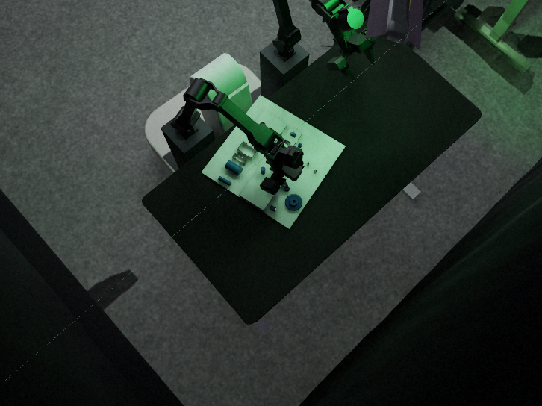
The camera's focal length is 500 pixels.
The range from the camera to the surface at (x=488, y=283) is 1.27 m.
The range from the camera to the surface at (x=410, y=186) is 2.68 m.
The range from the camera to the surface at (x=138, y=377) is 2.39 m.
The range from the camera to the surface at (x=467, y=334) is 1.04 m.
The range from the camera to the surface at (x=346, y=136) is 1.88 m.
The range from the camera to the surface at (x=488, y=224) is 2.24 m.
The range from the camera to the surface at (x=505, y=215) is 2.05 m.
